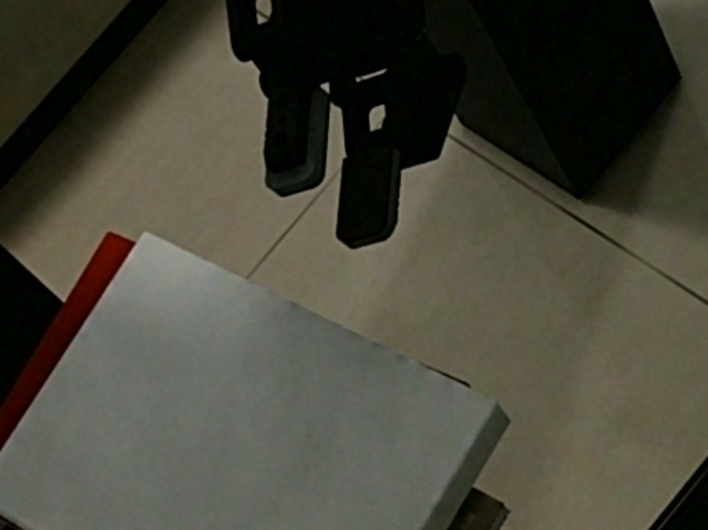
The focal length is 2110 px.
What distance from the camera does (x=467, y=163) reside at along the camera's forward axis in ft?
6.11

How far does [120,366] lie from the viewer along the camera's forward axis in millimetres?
951

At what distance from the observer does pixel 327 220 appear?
6.191 feet

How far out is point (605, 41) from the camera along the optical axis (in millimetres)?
1703

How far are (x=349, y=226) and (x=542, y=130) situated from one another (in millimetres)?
935

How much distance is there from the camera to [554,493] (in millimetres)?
1702

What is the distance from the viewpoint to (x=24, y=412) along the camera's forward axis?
0.99m

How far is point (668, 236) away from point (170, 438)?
2.994 ft

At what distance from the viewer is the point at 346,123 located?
81.0cm

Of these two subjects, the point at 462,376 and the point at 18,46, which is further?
the point at 18,46

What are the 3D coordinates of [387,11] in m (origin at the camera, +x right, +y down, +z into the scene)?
(0.013, -0.097, 0.808)

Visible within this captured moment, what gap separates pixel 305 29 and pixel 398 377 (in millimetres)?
189

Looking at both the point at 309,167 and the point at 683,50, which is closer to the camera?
the point at 309,167

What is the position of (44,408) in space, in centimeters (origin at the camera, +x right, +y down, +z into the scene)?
(-14.0, 6.5, 95.5)

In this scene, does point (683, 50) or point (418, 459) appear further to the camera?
point (683, 50)

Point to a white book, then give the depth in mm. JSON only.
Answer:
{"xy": [200, 442], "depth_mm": 920}

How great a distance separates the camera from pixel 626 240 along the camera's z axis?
177.8cm

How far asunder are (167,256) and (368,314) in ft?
2.85
